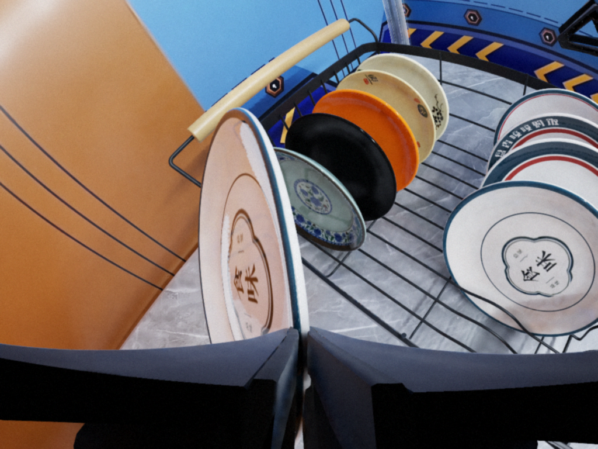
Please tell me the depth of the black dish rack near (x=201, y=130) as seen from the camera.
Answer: In this image, the depth of the black dish rack near (x=201, y=130) is roughly 23.3 centimetres.
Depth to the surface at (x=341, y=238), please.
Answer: The surface at (x=341, y=238) appears at a camera distance of 30.5 centimetres.
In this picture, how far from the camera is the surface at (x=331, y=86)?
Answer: The surface at (x=331, y=86) appears at a camera distance of 52.1 centimetres.
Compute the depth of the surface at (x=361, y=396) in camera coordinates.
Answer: Seen from the camera, the surface at (x=361, y=396) lies at a depth of 1.5 centimetres.
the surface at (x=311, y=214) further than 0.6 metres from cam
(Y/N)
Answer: N
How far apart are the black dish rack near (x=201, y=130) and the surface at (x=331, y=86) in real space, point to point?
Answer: The distance of the black dish rack near (x=201, y=130) from the surface at (x=331, y=86) is about 39.7 centimetres.
